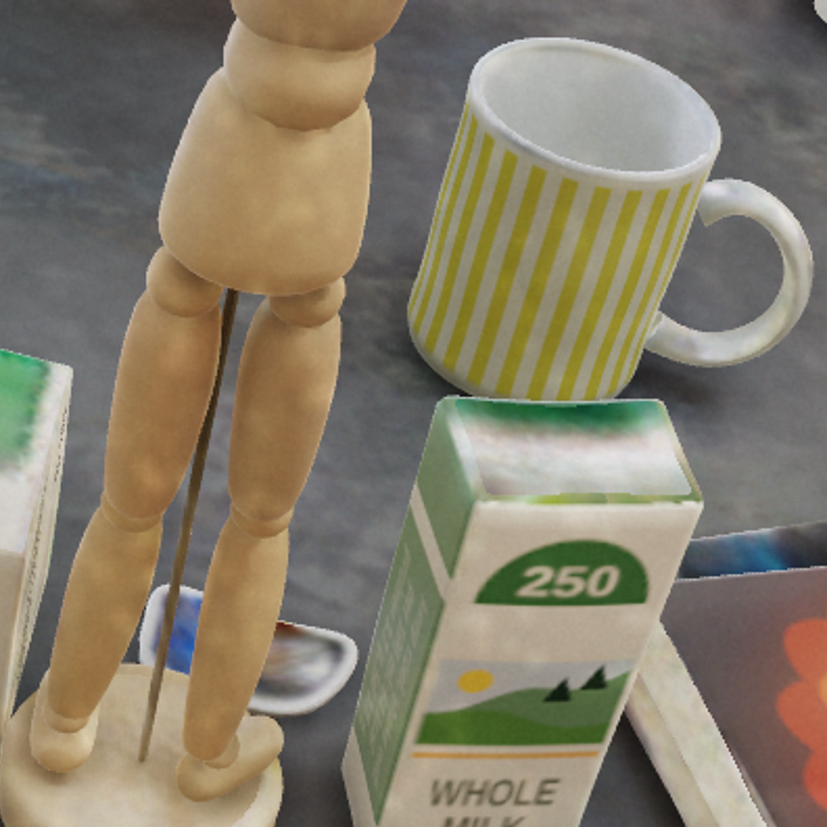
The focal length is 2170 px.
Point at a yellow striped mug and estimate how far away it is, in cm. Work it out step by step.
Pixel: (533, 310)
Edges: (438, 193), (809, 295)
Size in the image = sqrt((809 - 438)^2 + (295 - 193)^2) = 385 px
True size: about 12.2 cm
Depth = focal length * true size / size in the image = 2170 * 12.2 / 385 = 68.8 cm
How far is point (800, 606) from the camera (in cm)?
58.4
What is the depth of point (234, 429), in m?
0.460
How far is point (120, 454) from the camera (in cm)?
45.7
